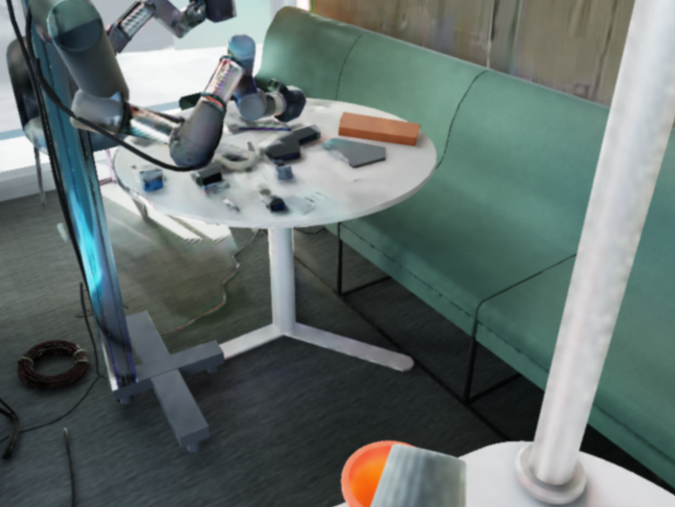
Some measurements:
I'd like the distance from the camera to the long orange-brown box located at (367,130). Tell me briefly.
Maybe 208 centimeters.
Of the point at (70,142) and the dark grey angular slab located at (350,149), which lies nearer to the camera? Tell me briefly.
Looks like the point at (70,142).
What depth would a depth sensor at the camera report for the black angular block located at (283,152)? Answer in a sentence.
The camera is 193 centimeters from the black angular block located at (283,152).
